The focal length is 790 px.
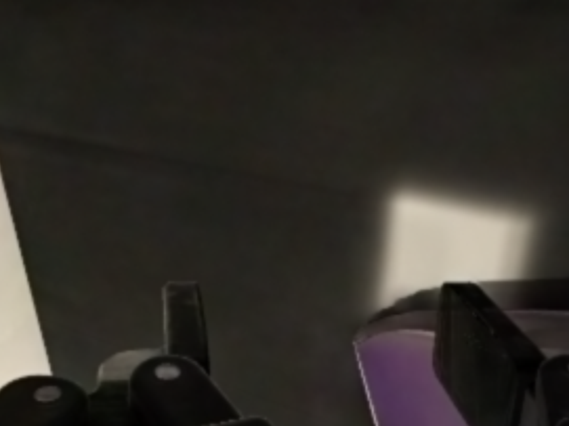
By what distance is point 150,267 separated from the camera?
0.306 m

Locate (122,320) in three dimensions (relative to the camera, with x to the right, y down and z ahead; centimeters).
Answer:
(-7.0, 4.6, 33.1)

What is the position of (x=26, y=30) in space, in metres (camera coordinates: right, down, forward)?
(-0.094, -0.067, 0.278)

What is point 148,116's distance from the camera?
27.0cm

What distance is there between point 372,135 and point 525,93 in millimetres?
43

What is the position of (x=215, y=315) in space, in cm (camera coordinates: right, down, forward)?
(-2.7, 4.0, 30.1)

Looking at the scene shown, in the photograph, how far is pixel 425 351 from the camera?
243mm

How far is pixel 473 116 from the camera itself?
21.8 cm

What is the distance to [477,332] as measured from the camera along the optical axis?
15.3cm

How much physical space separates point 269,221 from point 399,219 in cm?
4.6

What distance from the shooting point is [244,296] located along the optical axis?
0.949ft

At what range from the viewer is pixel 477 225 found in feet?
0.763

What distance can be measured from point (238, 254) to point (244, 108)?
57 millimetres

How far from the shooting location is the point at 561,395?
0.403 ft

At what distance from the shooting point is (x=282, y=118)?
0.245m
